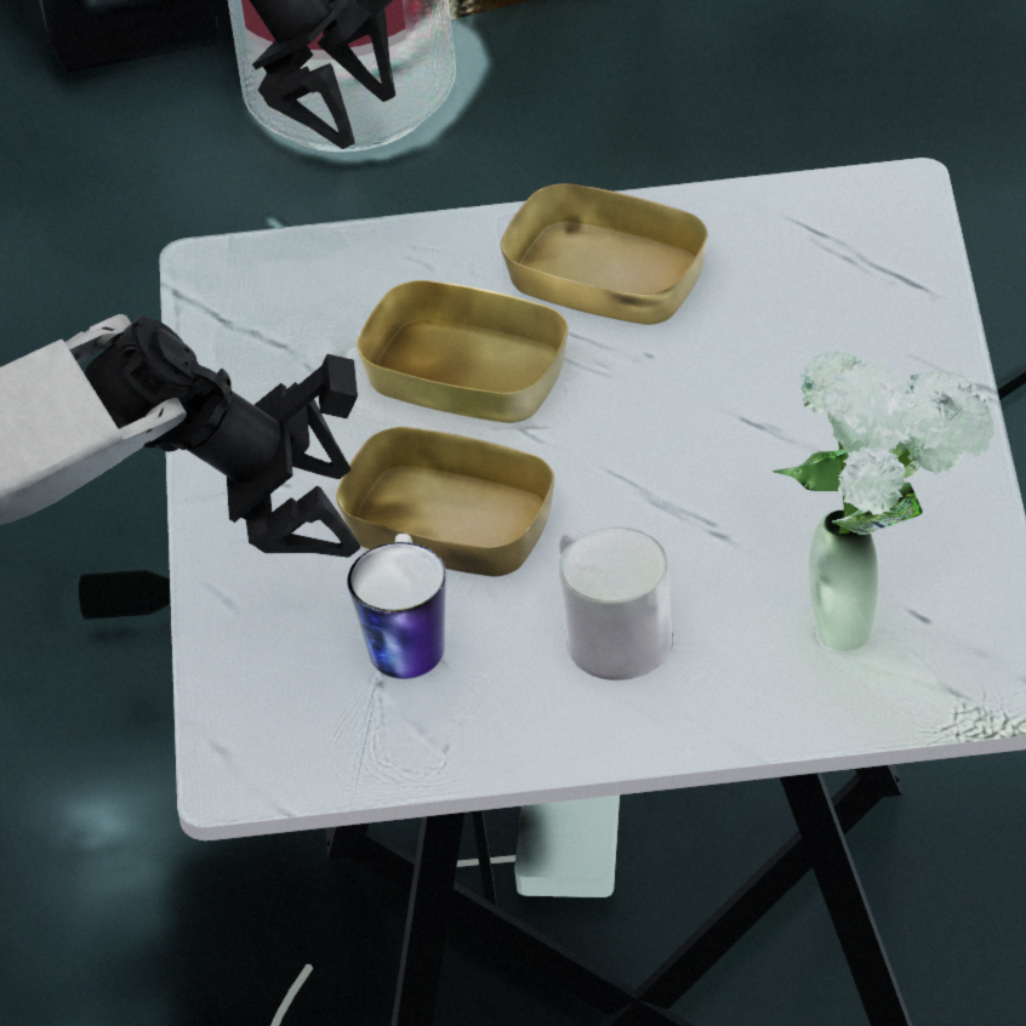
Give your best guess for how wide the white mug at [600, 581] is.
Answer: Around 0.08 meters across.
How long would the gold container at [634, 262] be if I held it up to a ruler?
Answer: About 0.18 meters, I think.
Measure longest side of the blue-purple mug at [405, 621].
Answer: 0.11 meters end to end.
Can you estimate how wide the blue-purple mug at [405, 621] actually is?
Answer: Close to 0.07 meters.
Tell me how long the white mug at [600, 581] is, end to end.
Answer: Somewhere around 0.12 meters.
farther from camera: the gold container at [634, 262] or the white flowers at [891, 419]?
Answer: I think the gold container.
